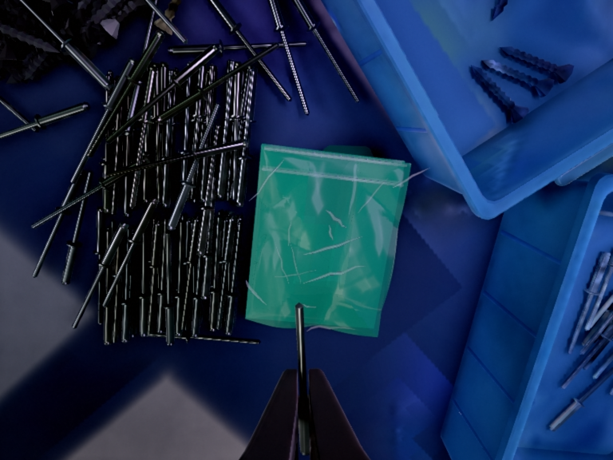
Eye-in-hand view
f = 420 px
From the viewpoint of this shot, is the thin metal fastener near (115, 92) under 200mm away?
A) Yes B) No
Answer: A) Yes
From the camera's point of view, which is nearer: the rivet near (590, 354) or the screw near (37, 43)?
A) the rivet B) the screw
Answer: B) the screw
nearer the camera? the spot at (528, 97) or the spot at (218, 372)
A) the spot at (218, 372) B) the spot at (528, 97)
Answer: B) the spot at (528, 97)
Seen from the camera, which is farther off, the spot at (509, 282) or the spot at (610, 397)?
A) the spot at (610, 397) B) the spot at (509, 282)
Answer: A) the spot at (610, 397)
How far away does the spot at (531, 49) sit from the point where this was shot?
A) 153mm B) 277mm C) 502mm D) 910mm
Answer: A) 153mm
